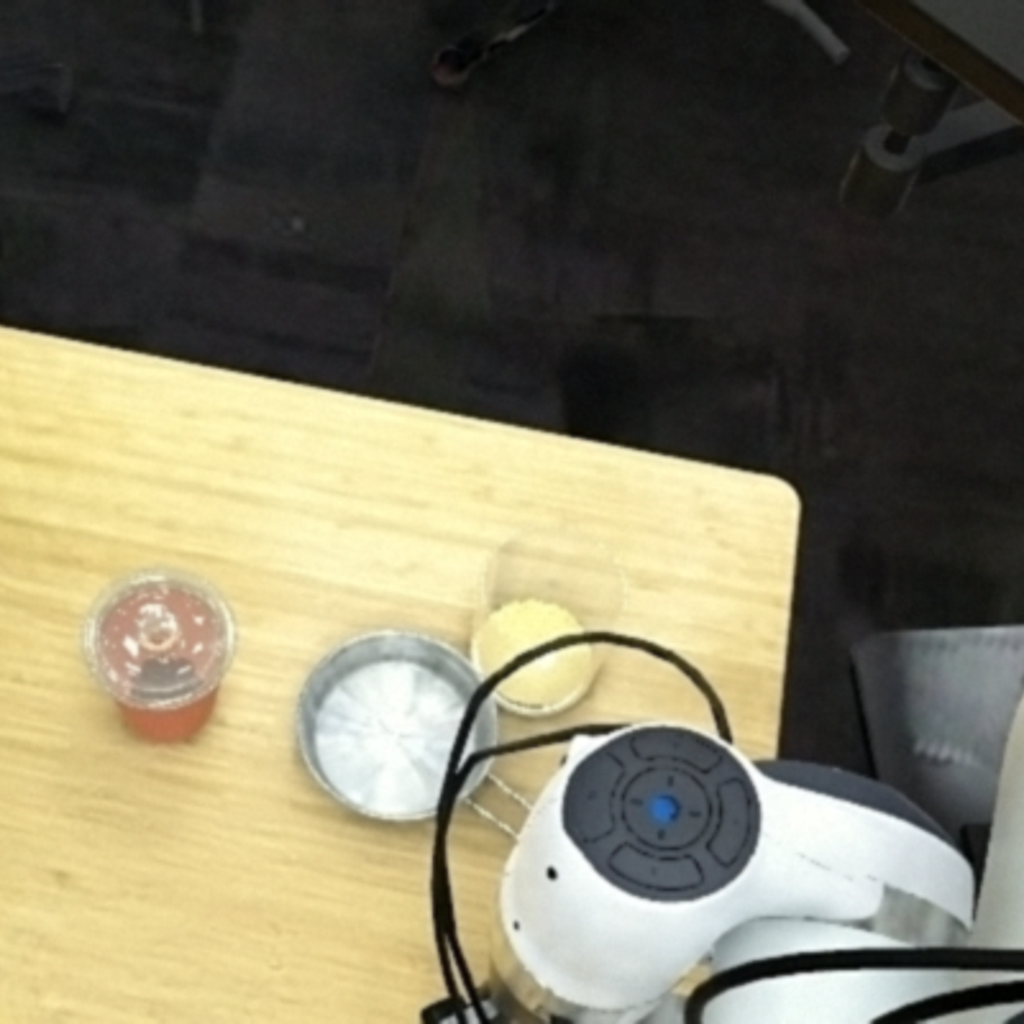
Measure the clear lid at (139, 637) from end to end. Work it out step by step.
Physical size ≈ 9.0 cm
Endpoints: (80, 637), (238, 637)
Apparent size = 238 - 80 = 158 px
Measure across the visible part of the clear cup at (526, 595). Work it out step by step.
Physical size ≈ 8.9 cm
Endpoints: (476, 613), (619, 563)
Apparent size = sqrt((619 - 476)^2 + (613 - 563)^2) = 151 px
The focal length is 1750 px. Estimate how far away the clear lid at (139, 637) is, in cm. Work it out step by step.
Distance = focal length * physical size / apparent size = 1750 * 9.0 / 158 = 99.7 cm
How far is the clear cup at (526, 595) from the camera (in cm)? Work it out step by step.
Distance = focal length * physical size / apparent size = 1750 * 8.9 / 151 = 103.1 cm
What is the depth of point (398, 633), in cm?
107.1
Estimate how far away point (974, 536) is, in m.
1.978
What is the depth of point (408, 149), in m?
2.246
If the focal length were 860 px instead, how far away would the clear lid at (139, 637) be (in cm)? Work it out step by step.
Distance = focal length * physical size / apparent size = 860 * 9.0 / 158 = 49.0 cm
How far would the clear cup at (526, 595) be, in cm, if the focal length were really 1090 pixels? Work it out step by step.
Distance = focal length * physical size / apparent size = 1090 * 8.9 / 151 = 64.2 cm
